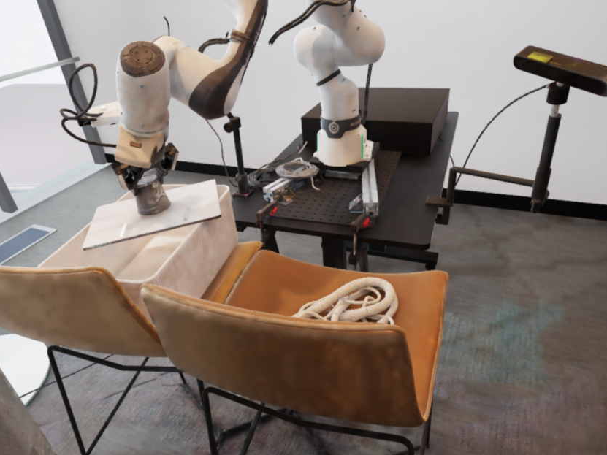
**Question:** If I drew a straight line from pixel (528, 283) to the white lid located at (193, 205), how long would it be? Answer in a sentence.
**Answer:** The segment joining pixel (528, 283) and the white lid located at (193, 205) has a length of 66.1 in.

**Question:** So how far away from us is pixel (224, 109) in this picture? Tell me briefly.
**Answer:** The camera's distance to pixel (224, 109) comes out to 30.1 in.

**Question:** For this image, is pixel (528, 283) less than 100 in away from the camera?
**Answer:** Yes.

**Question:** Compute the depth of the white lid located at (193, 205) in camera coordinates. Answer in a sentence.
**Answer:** In camera coordinates, the white lid located at (193, 205) has a depth of 38.0 in.

